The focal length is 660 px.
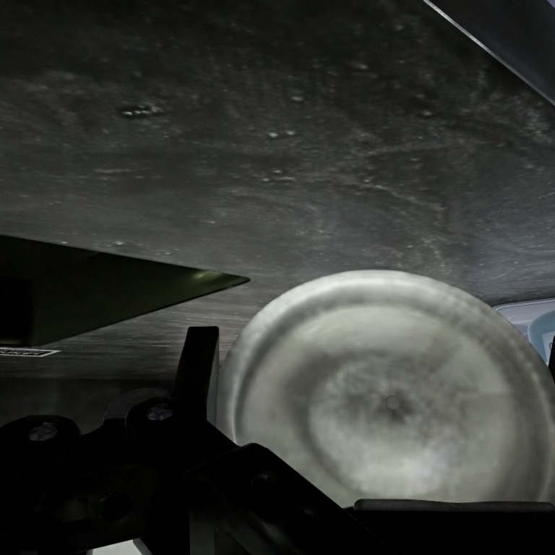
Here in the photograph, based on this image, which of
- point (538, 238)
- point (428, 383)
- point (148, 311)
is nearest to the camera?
point (428, 383)

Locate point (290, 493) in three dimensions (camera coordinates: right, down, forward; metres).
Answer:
(0.002, 0.029, 0.089)

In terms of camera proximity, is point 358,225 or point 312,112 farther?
point 358,225

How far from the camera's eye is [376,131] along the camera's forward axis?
0.187m

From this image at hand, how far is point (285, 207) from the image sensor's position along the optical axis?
242 millimetres

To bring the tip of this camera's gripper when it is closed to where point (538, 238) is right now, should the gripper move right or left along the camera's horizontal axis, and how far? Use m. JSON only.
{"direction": "right", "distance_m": 0.096}

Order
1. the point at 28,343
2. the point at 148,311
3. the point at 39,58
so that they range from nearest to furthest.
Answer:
1. the point at 39,58
2. the point at 148,311
3. the point at 28,343

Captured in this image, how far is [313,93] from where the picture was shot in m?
0.164

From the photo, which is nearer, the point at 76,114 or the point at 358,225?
the point at 76,114

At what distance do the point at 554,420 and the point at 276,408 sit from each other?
0.211 feet

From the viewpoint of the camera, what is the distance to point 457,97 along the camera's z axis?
0.564 ft

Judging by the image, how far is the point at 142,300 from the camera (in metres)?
0.416

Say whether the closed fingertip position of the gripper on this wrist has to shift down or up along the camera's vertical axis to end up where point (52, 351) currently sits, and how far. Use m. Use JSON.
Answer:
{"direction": "down", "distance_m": 0.042}

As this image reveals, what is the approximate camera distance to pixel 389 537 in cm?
9.1

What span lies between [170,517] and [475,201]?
0.589 ft

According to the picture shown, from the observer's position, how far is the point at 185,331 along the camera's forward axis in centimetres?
48.3

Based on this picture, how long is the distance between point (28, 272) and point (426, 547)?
0.678m

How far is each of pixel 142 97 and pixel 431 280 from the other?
87 mm

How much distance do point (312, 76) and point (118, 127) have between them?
53 millimetres

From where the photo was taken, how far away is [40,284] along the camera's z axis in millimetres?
513

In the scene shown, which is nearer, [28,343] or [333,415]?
[333,415]

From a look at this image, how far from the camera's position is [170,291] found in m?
0.397

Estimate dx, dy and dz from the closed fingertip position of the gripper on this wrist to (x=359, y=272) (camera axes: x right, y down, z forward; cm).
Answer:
(-0.4, -1.8, 0.5)

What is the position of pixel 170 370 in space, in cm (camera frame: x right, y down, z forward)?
(-11.5, 10.0, 71.4)

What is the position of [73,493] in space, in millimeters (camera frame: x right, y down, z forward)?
(-33, 35, 108)

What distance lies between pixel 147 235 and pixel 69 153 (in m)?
0.078

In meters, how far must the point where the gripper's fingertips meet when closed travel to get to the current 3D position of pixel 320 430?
0.029
